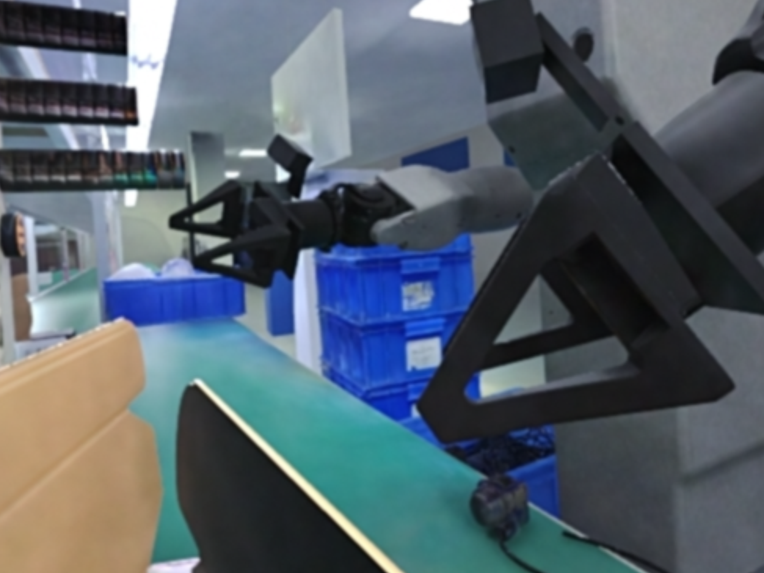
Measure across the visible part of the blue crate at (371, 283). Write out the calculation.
Physical span ≈ 17.0 cm
Edges: (393, 254), (397, 318)
Span in pixels = √((397 − 393)² + (318 − 254)²) = 64 px
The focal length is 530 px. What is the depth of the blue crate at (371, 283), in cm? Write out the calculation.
Depth = focal length × physical span / span in pixels = 530 × 17.0 / 64 = 140.8 cm
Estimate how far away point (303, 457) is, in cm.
69.7
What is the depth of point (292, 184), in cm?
56.2
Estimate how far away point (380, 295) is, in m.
1.393
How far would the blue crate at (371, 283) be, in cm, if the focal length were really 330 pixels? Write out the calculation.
Depth = focal length × physical span / span in pixels = 330 × 17.0 / 64 = 87.7 cm
